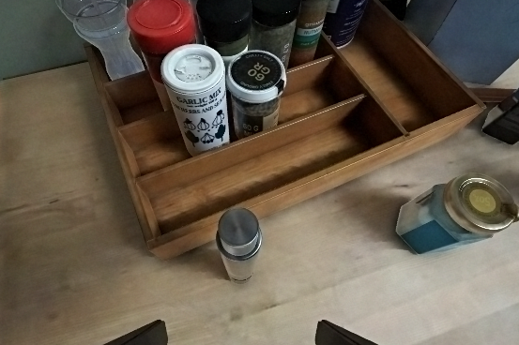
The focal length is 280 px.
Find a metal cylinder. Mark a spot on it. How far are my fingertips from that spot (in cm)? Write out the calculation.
Where the fingertips would meet: at (241, 329), depth ≈ 10.4 cm
Metal cylinder: at (232, 237), depth ≈ 12.9 cm
Forward = object depth − fingertip depth = 12.9 − 10.4 = 2.5 cm
Right of the fingertips ≈ -0.4 cm
Down from the fingertips ≈ -3.0 cm
Straight-line distance = √(forward² + right² + down²) = √(2.5² + (-0.4)² + (-3.0)²) = 3.9 cm
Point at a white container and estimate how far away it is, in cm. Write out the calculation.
Location: (196, 109)
Edge pixels: (172, 106), (225, 88)
Span in the image = √((225 − 172)² + (106 − 88)²) = 56 px
True span ≈ 4.8 cm
Distance from the camera = focal length × true span ÷ span in the image = 280 × 4.8 ÷ 56 = 24.0 cm
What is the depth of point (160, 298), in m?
0.262
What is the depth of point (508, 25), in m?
0.296
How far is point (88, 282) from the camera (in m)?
0.268
